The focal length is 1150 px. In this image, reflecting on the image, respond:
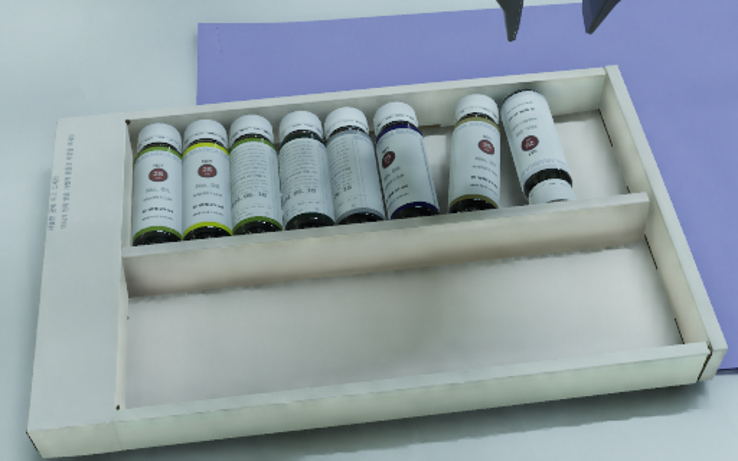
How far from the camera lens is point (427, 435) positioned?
0.481 metres

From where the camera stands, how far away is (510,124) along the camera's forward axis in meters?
0.572

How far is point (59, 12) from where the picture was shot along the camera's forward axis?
2.226ft

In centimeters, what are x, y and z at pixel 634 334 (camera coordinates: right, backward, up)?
(11.7, -50.7, -4.6)

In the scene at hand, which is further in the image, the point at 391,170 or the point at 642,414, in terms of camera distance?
the point at 391,170

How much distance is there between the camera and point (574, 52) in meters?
0.637

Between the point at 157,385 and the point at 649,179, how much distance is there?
241 mm

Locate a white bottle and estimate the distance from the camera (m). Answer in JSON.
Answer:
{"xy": [519, 107], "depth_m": 0.573}

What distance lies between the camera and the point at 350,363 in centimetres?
50.2

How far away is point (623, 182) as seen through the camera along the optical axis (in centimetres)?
56.7

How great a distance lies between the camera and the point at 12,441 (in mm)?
485

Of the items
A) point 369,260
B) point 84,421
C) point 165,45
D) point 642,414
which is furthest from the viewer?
point 165,45

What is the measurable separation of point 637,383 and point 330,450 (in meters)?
0.131

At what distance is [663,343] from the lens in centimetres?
50.3

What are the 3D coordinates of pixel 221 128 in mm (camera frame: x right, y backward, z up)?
(-74, -576, 51)

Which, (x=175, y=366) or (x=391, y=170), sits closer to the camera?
(x=175, y=366)

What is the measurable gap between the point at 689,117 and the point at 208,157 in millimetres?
250
